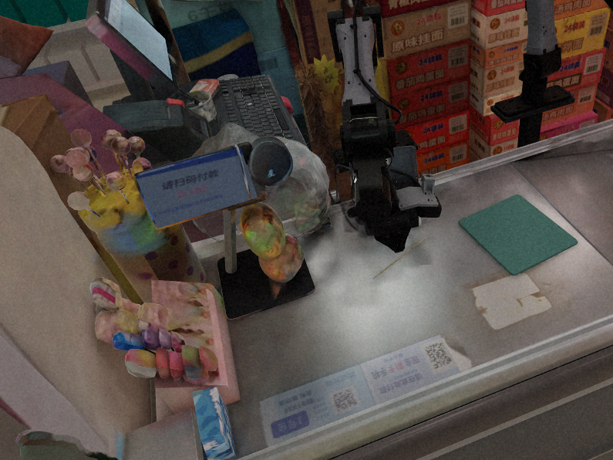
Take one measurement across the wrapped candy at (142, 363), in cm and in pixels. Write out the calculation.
Actual size: about 4.0 cm
Endpoints: (125, 363), (155, 363)
Size in pixels = 155 - 125 = 30 px
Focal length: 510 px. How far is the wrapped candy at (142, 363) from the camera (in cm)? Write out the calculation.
Distance = focal length * actual size / size in pixels = 510 * 4.0 / 30 = 68.0 cm
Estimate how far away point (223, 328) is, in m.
0.900
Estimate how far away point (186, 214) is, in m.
0.826
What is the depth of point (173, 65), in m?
1.165
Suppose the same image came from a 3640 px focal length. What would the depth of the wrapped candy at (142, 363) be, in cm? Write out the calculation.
Distance = focal length * actual size / size in pixels = 3640 * 4.0 / 30 = 485.3 cm
